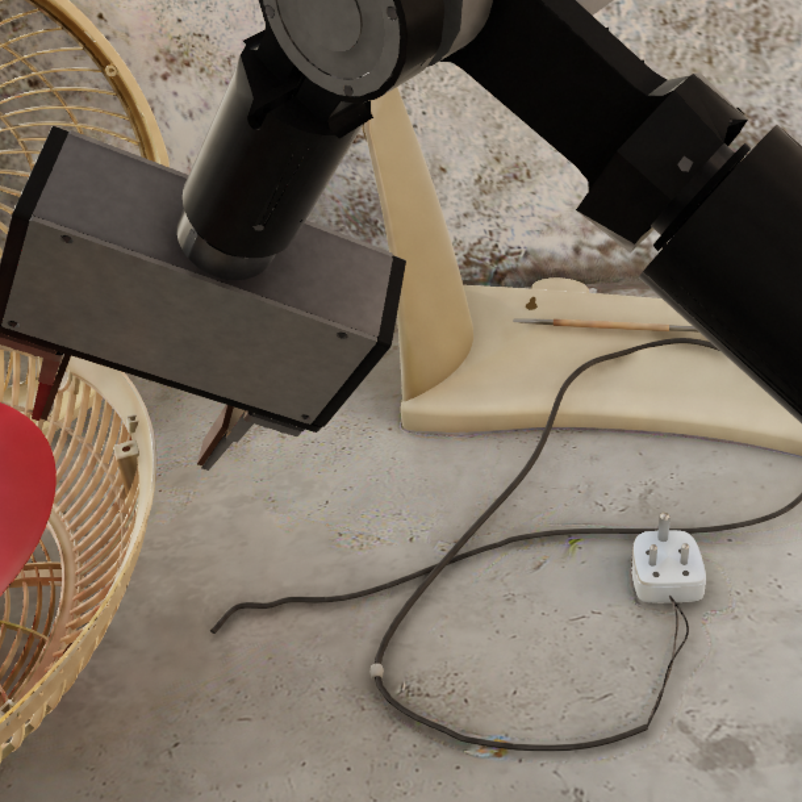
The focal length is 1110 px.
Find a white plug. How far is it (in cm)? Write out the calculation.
Pixel: (681, 563)
Endpoints: (631, 558), (700, 555)
Size in pixels = √((700 − 631)² + (558 − 555)²) = 69 px
Physical size ≈ 4.4 cm
Depth = focal length × physical size ÷ size in pixels = 1110 × 4.4 ÷ 69 = 70.8 cm
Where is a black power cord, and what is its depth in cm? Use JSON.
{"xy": [433, 571], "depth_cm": 72.2}
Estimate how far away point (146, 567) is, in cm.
74.4
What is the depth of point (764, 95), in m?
0.90
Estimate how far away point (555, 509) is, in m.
0.78
